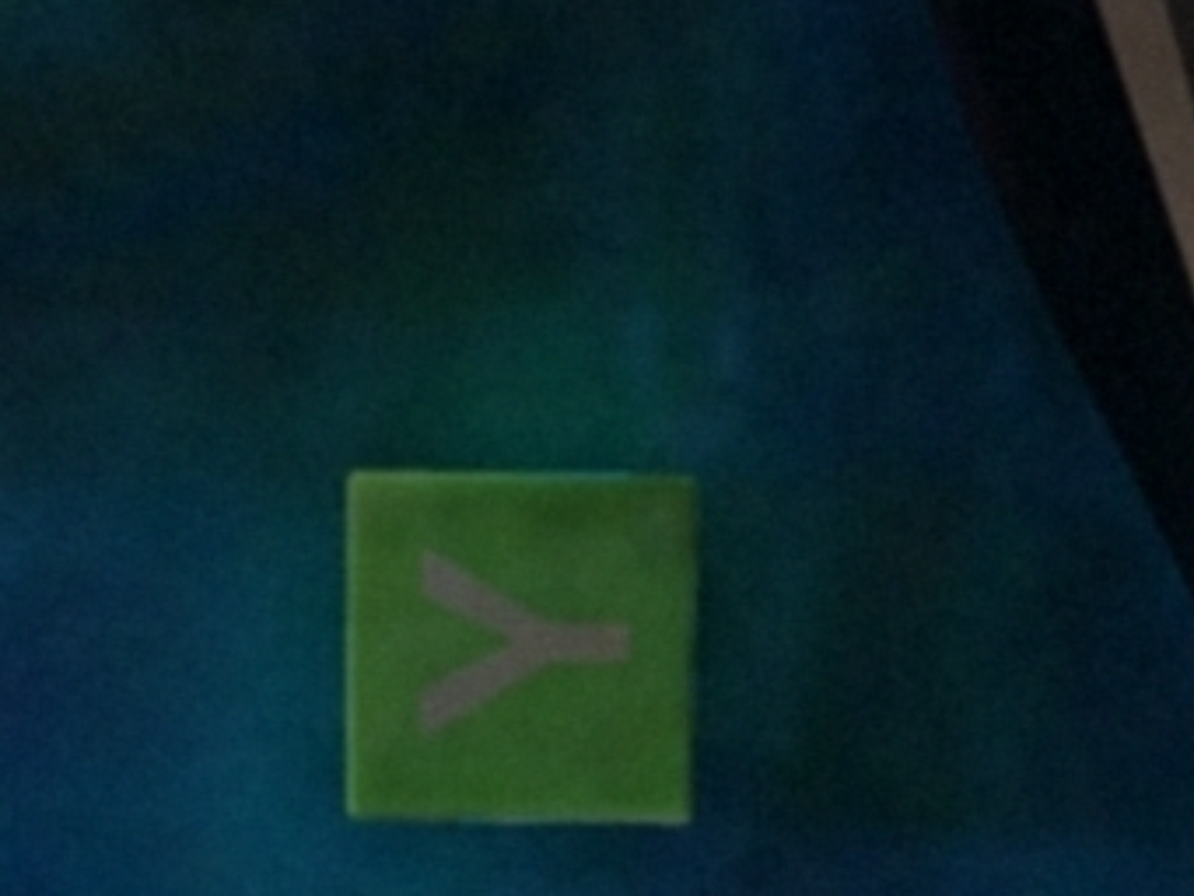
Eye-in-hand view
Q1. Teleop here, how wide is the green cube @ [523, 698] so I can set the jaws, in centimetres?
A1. 3.0 centimetres

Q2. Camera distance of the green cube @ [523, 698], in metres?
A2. The depth is 0.152 metres.

